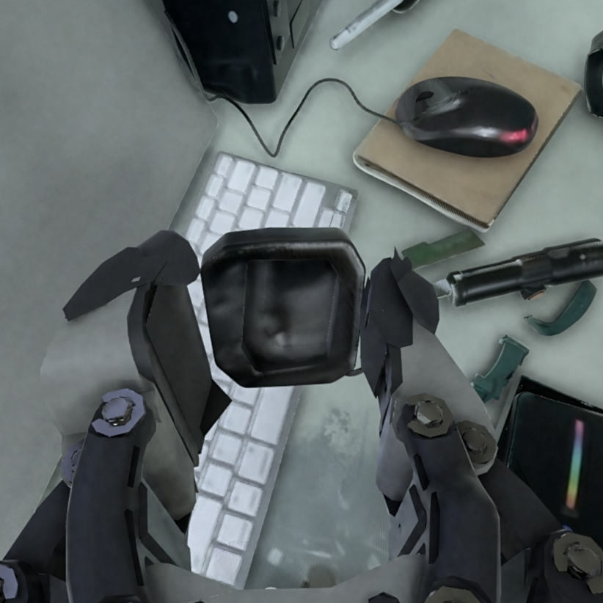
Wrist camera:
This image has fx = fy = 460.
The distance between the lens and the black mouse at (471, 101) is 13.3 inches.
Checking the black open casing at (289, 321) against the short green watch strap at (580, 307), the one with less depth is the black open casing.
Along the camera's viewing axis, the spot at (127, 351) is 3.2 inches out.
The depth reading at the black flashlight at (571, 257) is 12.2 inches.
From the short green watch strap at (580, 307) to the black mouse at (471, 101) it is 6.4 inches.
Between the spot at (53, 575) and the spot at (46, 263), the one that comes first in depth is the spot at (53, 575).
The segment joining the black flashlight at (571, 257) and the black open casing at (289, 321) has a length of 10.1 inches.
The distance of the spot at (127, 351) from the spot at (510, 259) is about 11.5 inches.
